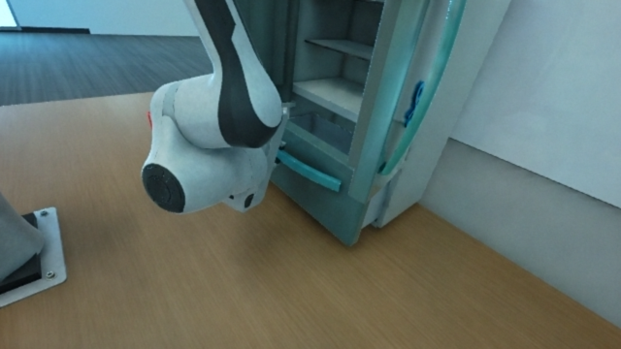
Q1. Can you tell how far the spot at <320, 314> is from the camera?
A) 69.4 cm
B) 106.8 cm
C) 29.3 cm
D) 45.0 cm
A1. D) 45.0 cm

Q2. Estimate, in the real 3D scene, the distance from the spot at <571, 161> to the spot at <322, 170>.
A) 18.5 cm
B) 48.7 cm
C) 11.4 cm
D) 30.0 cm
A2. B) 48.7 cm

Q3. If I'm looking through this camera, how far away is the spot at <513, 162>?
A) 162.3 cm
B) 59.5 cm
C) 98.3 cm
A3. B) 59.5 cm

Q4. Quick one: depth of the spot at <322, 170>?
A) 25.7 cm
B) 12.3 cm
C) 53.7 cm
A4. C) 53.7 cm

